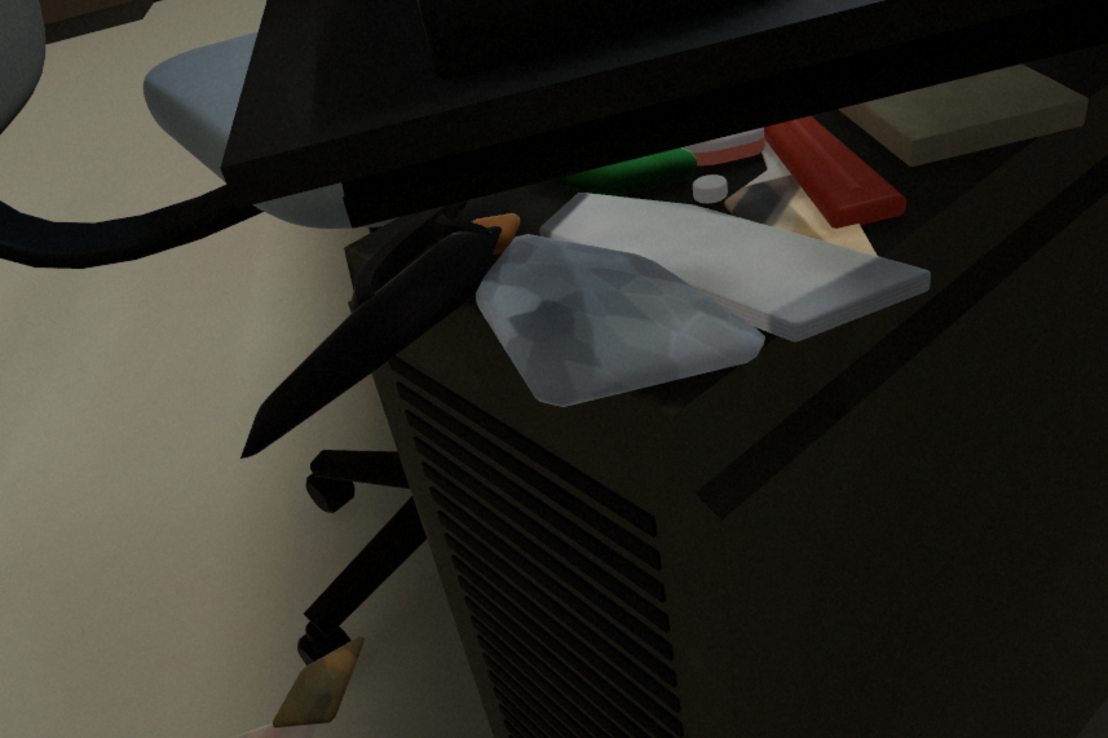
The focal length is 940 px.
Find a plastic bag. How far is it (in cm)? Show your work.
Pixel: (596, 299)
Edge pixels: (478, 308), (753, 358)
Span in pixels = sqrt((753 - 478)**2 + (358 - 308)**2) = 280 px
Physical span ~ 9.9 cm
Depth = focal length * physical span / span in pixels = 940 * 9.9 / 280 = 33.2 cm
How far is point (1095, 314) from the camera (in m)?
0.445
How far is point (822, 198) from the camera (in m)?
0.360
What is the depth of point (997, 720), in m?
0.611
